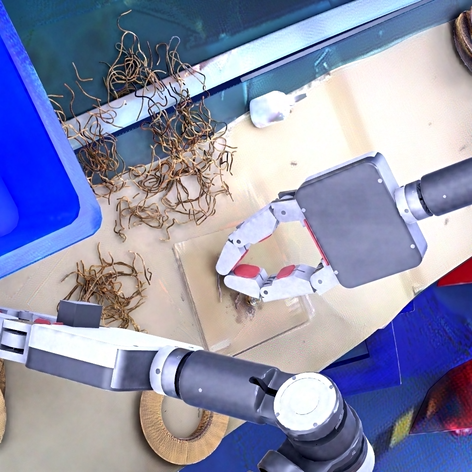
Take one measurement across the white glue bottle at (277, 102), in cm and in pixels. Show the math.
Physical span ≈ 4.2 cm
Edge pixels: (273, 90), (284, 119)
Apparent span = √((284 − 273)² + (119 − 90)²) = 31 px
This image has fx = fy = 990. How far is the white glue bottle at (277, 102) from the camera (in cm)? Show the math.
Depth = focal length × physical span / apparent span = 990 × 4.2 / 31 = 134.1 cm
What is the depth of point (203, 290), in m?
1.30
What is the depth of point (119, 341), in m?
0.90
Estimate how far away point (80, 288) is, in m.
1.20
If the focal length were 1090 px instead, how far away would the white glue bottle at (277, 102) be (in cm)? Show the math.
Depth = focal length × physical span / apparent span = 1090 × 4.2 / 31 = 147.7 cm
